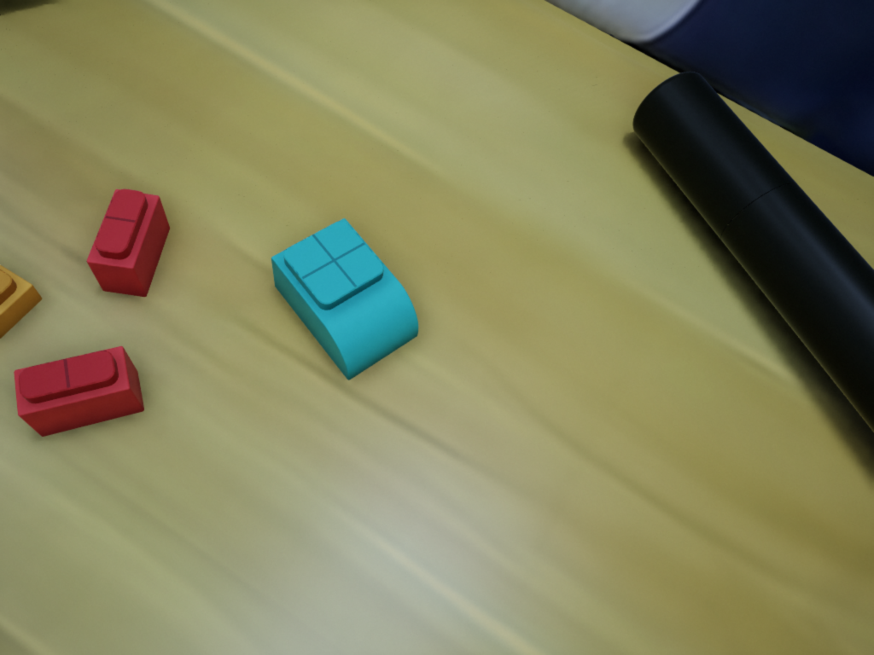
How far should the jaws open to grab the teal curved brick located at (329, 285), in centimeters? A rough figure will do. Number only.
5
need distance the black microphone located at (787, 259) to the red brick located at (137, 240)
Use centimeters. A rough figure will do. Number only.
23
